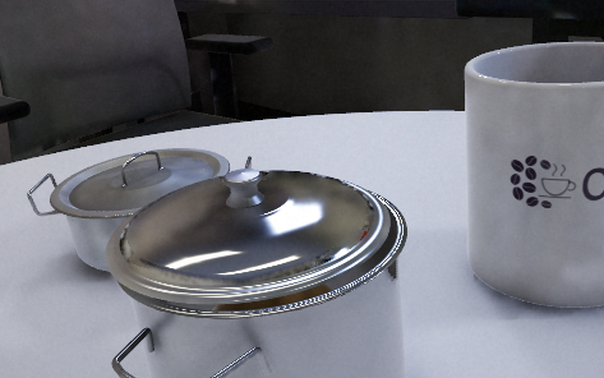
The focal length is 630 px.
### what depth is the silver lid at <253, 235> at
roughly 18 centimeters

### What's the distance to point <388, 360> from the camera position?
roughly 20 centimeters

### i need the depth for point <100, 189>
roughly 35 centimeters

